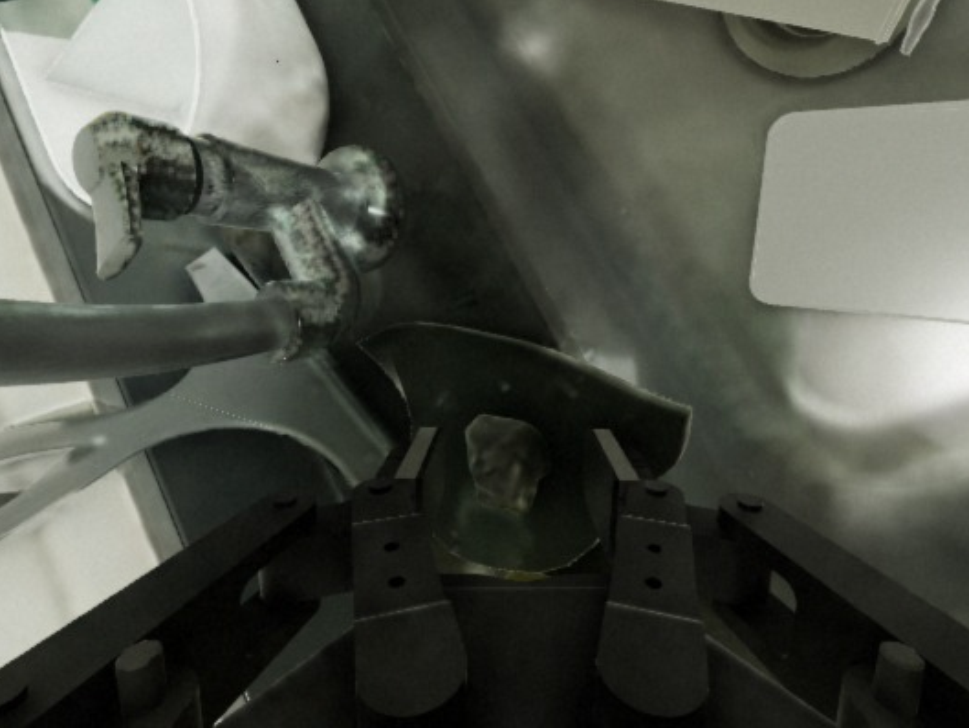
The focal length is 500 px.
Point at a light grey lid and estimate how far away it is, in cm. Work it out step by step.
Pixel: (931, 220)
Edge pixels: (882, 315), (903, 104)
Apparent size = √((903 − 882)² + (315 − 104)²) = 212 px
Actual size ≈ 10.0 cm
Depth = focal length × actual size / apparent size = 500 × 10.0 / 212 = 23.6 cm
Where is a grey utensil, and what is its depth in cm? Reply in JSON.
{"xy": [308, 386], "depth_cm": 21.6}
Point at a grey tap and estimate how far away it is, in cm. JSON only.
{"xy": [365, 206], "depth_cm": 19.9}
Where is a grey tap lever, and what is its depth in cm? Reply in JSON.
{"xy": [132, 169], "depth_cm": 12.9}
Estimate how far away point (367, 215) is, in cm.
19.9
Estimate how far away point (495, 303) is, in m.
0.190
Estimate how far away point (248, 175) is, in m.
0.155
